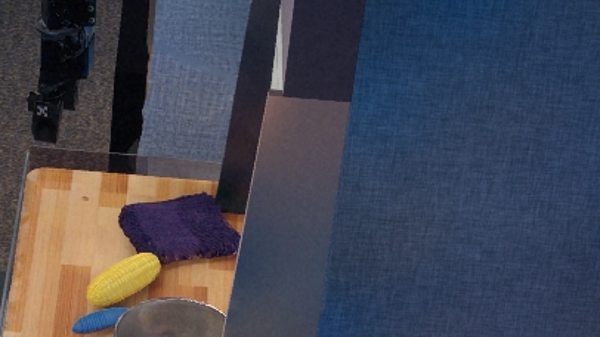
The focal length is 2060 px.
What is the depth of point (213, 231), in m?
2.111
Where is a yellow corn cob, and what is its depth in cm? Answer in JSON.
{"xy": [113, 281], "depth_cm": 200.0}
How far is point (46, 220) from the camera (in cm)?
212.1
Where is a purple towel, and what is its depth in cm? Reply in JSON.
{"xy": [197, 235], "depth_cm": 209.5}
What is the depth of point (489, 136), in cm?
224.6
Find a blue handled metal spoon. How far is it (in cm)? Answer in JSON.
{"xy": [102, 317], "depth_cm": 197.4}
